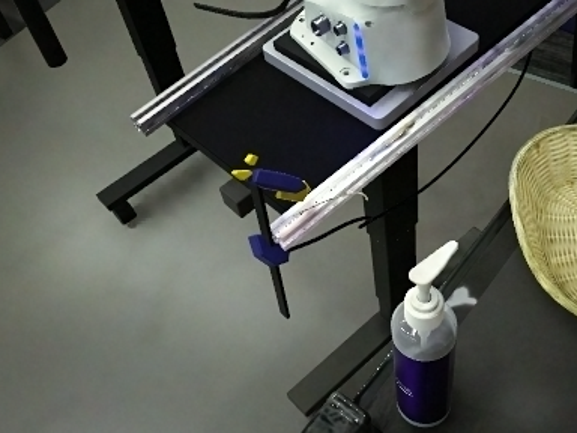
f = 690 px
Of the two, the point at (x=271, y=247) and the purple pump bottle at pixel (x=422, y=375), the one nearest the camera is the purple pump bottle at pixel (x=422, y=375).
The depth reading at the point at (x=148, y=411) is 1533 mm.
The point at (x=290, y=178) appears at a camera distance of 688 mm.
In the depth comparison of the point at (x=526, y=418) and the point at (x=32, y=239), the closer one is the point at (x=526, y=418).
